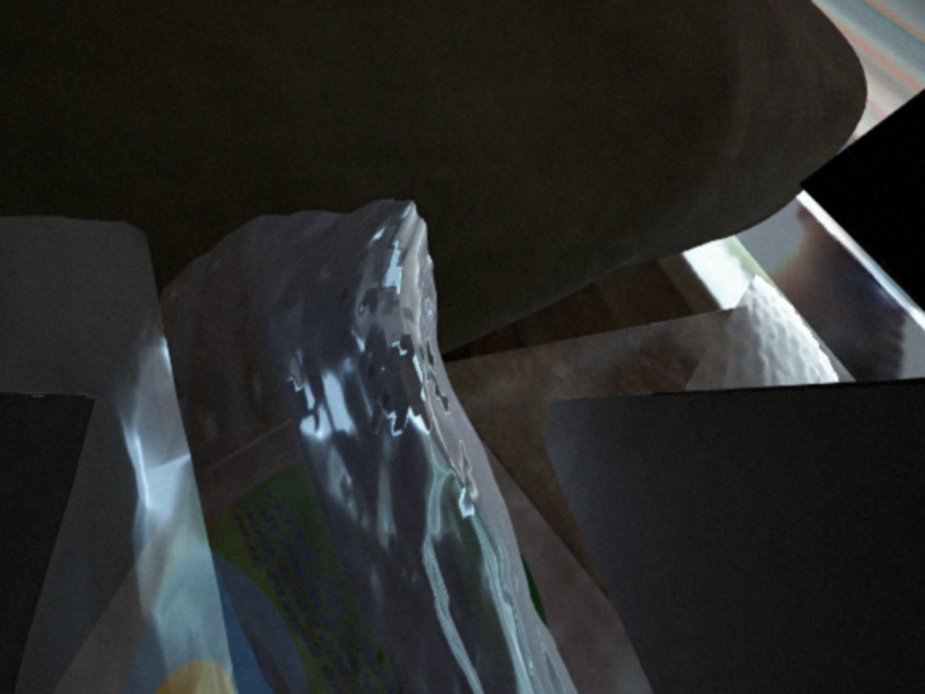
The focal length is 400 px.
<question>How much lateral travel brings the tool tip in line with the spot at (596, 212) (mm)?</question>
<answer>66 mm to the right</answer>
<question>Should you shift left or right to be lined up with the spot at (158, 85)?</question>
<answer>Left</answer>
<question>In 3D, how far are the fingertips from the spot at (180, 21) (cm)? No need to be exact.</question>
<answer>About 8 cm</answer>
